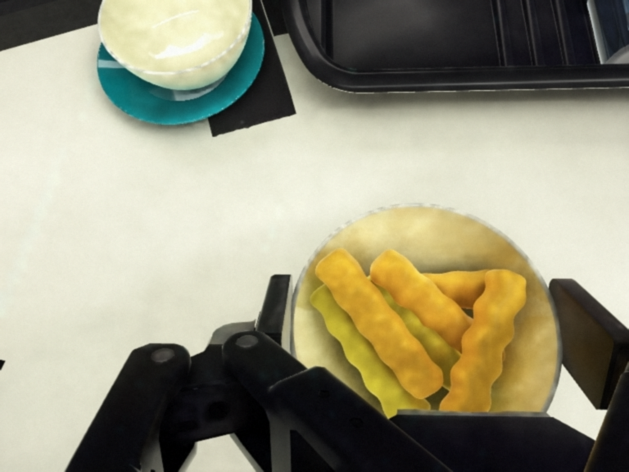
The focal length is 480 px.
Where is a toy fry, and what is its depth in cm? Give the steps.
Position in the image: (334, 276)
Edges: (326, 255), (433, 393)
Size in pixels = sqrt((433 - 326)^2 + (393 - 255)^2) = 175 px
Actual size ≈ 5.5 cm
Depth = focal length * actual size / size in pixels = 480 * 5.5 / 175 = 15.1 cm
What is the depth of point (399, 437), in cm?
7.8
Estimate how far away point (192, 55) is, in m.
0.288
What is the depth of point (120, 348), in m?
0.236
